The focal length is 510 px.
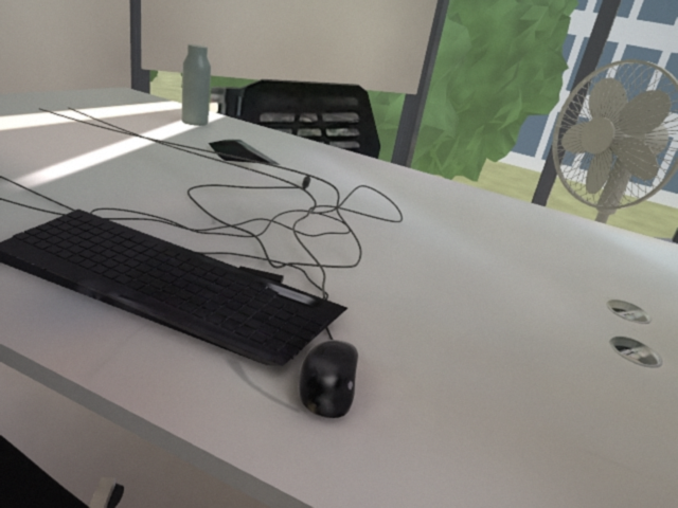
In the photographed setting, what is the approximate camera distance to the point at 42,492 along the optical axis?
0.59m

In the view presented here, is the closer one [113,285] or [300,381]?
[300,381]

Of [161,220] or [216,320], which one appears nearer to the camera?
[216,320]

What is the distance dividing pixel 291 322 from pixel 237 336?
0.06m

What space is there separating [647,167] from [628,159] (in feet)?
0.24

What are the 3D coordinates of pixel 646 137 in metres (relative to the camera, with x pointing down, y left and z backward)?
(-0.358, -0.942, -1.558)

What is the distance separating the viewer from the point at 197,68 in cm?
128.4

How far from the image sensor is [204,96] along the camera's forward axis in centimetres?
132.8

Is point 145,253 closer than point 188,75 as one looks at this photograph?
Yes

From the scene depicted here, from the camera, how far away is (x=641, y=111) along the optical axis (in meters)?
1.49

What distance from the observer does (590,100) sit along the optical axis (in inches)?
63.94

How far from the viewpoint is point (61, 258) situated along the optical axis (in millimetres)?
631

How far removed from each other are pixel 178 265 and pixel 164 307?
87 millimetres

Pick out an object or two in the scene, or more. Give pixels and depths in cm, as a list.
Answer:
- black mouse [335,365]: 50.4 cm
- grey-green water bottle [191,83]: 129.9 cm

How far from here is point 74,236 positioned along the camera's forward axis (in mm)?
674

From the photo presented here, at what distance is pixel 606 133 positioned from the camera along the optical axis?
4.980 ft

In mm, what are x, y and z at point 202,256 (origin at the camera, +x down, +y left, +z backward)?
(4, 182, -680)

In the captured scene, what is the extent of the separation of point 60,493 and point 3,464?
0.09 metres
